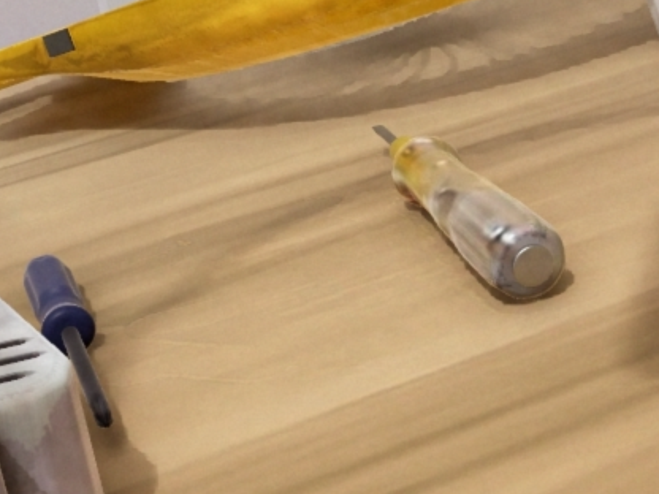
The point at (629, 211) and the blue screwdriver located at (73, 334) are 4.5 in apart.
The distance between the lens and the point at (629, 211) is 10.5 in.
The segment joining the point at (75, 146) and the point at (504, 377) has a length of 9.4 in.
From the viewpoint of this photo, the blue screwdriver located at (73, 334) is 9.8 in away.
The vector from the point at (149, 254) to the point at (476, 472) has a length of 5.4 in.
